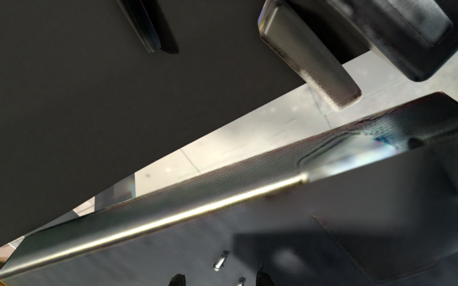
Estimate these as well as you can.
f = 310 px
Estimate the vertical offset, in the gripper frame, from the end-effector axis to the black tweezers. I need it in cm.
Up by 7.7 centimetres

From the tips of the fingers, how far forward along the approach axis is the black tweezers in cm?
Approx. 4.1 centimetres

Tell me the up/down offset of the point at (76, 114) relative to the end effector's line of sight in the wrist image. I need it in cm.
Up by 3.7 centimetres

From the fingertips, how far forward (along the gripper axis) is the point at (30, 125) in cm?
Approx. 5.3 centimetres

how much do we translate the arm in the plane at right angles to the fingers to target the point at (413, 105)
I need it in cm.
Right by 7.0 centimetres, then up by 4.6 centimetres

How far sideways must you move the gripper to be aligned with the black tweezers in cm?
Left by 2.8 centimetres

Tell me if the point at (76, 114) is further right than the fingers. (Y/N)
N

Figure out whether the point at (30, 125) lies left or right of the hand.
Left

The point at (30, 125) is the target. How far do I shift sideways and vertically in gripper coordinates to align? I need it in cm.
Left by 8.4 centimetres, then up by 3.1 centimetres

